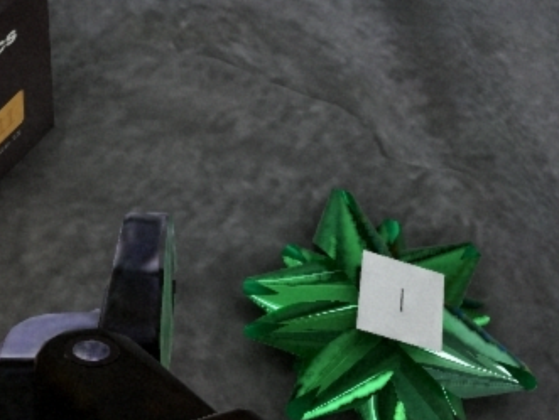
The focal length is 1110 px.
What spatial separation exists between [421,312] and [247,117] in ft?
0.234

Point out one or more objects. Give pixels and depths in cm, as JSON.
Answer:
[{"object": "green bow", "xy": [382, 346], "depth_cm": 24.6}]

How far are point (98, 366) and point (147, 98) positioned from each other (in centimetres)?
17.2

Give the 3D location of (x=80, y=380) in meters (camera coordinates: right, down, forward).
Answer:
(-0.020, 0.017, 0.111)

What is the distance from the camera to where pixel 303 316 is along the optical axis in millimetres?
247

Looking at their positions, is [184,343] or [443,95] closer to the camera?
[184,343]

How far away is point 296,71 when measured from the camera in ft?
0.967

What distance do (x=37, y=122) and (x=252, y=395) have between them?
0.268 feet

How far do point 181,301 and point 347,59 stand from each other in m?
0.087

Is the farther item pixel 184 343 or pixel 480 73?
pixel 480 73

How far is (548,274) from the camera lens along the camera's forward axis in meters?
0.275

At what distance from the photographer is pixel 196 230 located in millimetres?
265

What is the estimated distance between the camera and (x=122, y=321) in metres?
0.129

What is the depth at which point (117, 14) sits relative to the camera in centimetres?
29.3

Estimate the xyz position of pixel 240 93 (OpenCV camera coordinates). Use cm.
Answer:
(-1.0, -3.0, 28.8)

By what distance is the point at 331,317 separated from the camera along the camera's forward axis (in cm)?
24.7

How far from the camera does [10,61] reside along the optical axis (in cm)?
23.0
